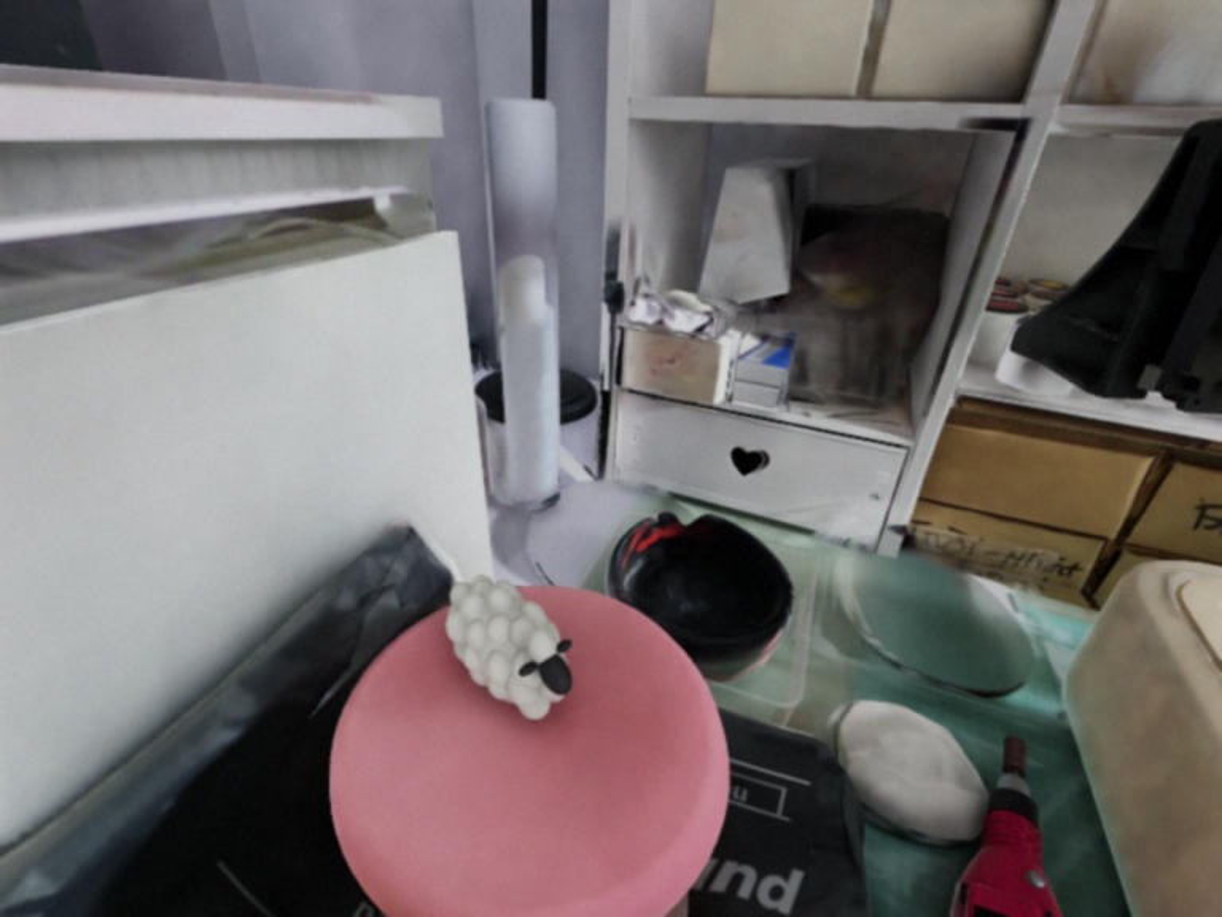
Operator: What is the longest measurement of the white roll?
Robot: 254 mm.
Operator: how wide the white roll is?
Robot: 37 mm.
